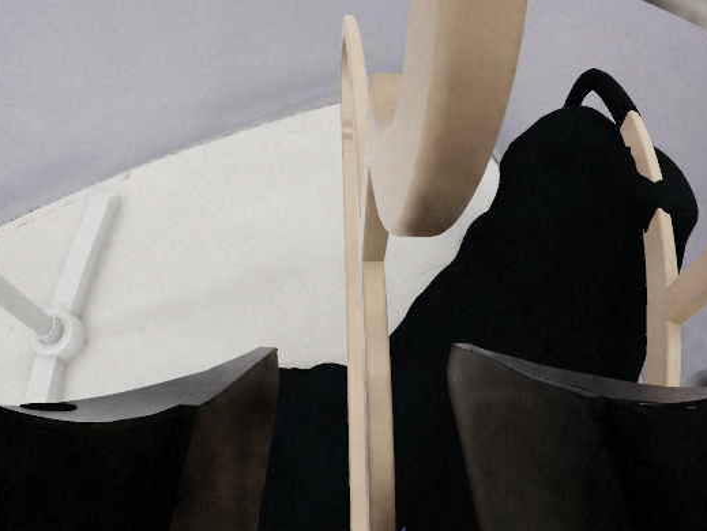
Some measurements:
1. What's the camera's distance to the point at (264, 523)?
roughly 0.31 m
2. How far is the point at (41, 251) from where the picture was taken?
roughly 0.46 m
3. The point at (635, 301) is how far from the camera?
roughly 0.15 m
